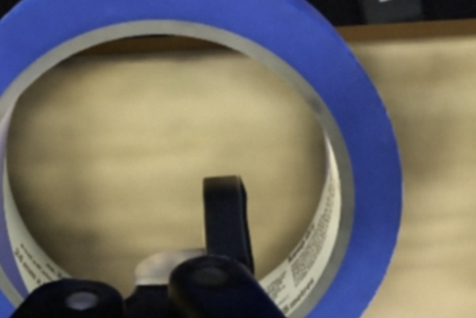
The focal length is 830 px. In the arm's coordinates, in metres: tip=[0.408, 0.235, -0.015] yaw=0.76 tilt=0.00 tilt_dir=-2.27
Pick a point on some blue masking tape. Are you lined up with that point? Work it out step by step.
Blue masking tape: at (357, 202)
Spot straight below the gripper: (352, 198)
Error right in the picture ≈ 0.001 m
Error up in the picture ≈ -0.001 m
Picture right, in the arm's axes = (cos(yaw), sin(yaw)) = (cos(0.76), sin(0.76)) = (0.725, 0.689)
Picture up, in the arm's axes = (-sin(yaw), cos(yaw)) = (-0.689, 0.725)
Move = error right · picture right + error up · picture up = 0.001 · (0.725, 0.689) + (-0.001) · (-0.689, 0.725) = (0.001, 0.000) m
Goal = tip + move = (0.408, 0.235) + (0.001, 0.000) = (0.409, 0.235) m
Distance to move = √(0.001² + 0.000²) = 0.001 m
Lined up (within 0.02 m)? 0.001 < 0.02, so yes
